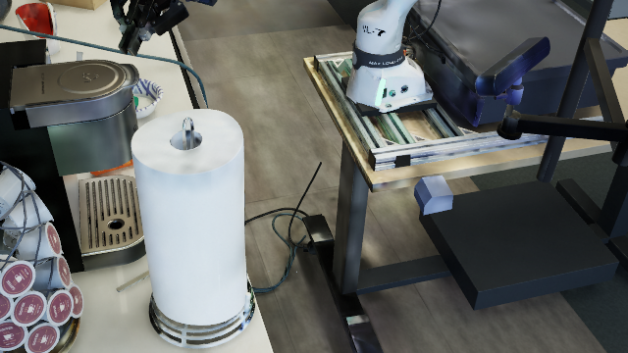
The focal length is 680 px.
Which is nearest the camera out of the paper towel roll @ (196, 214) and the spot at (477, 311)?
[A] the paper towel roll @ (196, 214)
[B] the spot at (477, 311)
[A]
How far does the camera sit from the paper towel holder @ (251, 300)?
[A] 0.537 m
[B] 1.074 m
[B]
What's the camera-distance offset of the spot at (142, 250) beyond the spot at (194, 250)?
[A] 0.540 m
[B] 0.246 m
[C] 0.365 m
[B]
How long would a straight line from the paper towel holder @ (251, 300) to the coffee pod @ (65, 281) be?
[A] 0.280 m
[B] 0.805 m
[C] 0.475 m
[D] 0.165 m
[A]
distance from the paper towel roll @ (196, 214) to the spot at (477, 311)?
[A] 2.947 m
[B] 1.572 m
[B]
